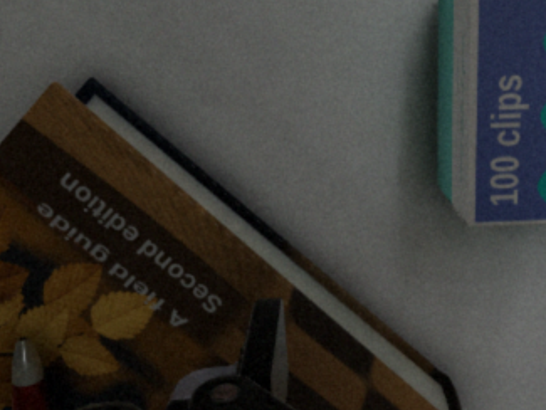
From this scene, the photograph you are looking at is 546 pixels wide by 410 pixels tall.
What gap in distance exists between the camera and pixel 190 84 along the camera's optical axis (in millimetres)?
253

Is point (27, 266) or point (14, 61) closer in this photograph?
point (27, 266)

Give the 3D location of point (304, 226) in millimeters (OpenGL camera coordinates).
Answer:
(14, -8, -265)

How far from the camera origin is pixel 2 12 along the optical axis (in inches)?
9.90

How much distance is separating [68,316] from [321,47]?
0.134m

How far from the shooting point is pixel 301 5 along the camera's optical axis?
0.241 meters

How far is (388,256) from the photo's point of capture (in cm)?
26.5

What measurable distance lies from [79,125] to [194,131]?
5.1 cm

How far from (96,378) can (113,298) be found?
0.032m

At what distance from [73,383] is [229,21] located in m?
0.144

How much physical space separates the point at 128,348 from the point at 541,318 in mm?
169

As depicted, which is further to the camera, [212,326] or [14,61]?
[14,61]

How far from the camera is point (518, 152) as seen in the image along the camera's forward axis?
7.59 inches

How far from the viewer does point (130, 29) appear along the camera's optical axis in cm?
24.9

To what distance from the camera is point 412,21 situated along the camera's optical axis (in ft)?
0.783

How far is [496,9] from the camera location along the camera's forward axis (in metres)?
0.182

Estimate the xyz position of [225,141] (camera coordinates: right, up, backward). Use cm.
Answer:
(-1.8, 2.5, -25.8)

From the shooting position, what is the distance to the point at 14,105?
26.1 centimetres

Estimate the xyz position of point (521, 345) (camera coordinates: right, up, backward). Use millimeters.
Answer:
(109, -61, -272)

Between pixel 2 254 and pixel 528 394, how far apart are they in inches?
8.66
